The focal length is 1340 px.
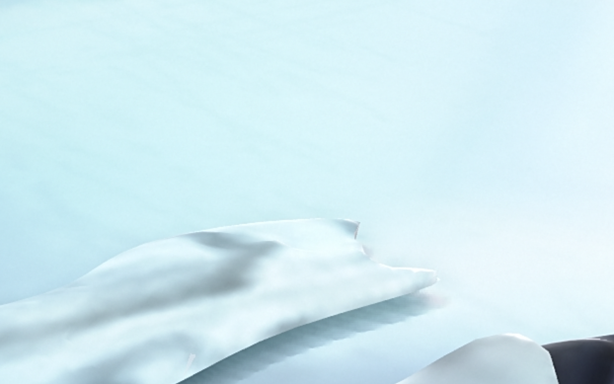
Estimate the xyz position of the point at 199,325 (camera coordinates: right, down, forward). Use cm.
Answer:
(-1.9, 2.4, 24.3)

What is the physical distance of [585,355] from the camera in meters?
0.232

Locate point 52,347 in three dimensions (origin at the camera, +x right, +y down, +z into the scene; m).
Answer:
(-0.044, 0.027, 0.235)

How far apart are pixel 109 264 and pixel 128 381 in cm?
4.1

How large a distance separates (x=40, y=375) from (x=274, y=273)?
0.173 ft

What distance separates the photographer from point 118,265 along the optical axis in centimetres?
26.3

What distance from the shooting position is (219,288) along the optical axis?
25.5cm

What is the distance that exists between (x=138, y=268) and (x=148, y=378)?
0.117ft

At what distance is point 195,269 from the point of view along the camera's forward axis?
10.23 inches

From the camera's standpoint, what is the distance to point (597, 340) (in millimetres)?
238

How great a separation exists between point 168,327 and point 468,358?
69mm

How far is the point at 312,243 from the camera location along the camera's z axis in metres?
0.274

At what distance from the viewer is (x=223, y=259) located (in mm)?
265

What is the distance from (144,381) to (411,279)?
0.062 metres

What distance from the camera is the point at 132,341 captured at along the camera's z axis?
0.780 ft

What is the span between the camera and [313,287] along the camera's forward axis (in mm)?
259

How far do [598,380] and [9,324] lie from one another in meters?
0.104

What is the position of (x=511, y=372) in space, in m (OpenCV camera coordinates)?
(0.029, 0.026, 0.190)
